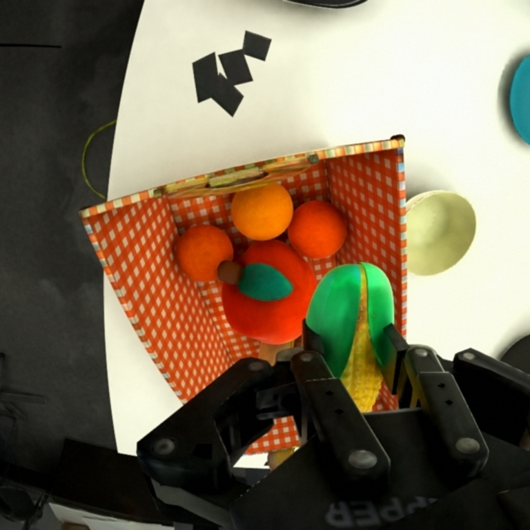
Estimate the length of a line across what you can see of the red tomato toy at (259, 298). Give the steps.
True size ≈ 7.5 cm
Endpoints: (247, 336), (279, 240)
Size in the image = √((279 − 247)² + (336 − 240)²) = 101 px
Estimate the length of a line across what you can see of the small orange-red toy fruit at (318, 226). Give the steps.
True size ≈ 4.5 cm
Endpoints: (307, 257), (327, 202)
Size in the image = √((327 − 307)² + (257 − 202)²) = 59 px
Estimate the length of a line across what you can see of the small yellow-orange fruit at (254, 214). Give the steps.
True size ≈ 4.5 cm
Endpoints: (232, 220), (292, 205)
Size in the image = √((292 − 232)² + (220 − 205)²) = 62 px
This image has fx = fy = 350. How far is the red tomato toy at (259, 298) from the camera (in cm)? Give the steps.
Distance from the camera = focal length × true size ÷ size in the image = 350 × 7.5 ÷ 101 = 26.0 cm
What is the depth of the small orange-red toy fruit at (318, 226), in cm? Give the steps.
Distance from the camera = focal length × true size ÷ size in the image = 350 × 4.5 ÷ 59 = 26.7 cm
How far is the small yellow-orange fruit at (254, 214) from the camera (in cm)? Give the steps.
Distance from the camera = focal length × true size ÷ size in the image = 350 × 4.5 ÷ 62 = 25.4 cm
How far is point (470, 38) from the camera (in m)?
0.233
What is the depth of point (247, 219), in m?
0.242
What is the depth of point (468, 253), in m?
0.348
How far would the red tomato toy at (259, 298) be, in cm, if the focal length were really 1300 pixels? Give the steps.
Distance from the camera = focal length × true size ÷ size in the image = 1300 × 7.5 ÷ 101 = 96.5 cm
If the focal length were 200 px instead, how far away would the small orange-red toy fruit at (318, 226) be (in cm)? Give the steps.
Distance from the camera = focal length × true size ÷ size in the image = 200 × 4.5 ÷ 59 = 15.3 cm
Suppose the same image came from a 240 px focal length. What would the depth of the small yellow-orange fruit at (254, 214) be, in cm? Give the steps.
Distance from the camera = focal length × true size ÷ size in the image = 240 × 4.5 ÷ 62 = 17.4 cm
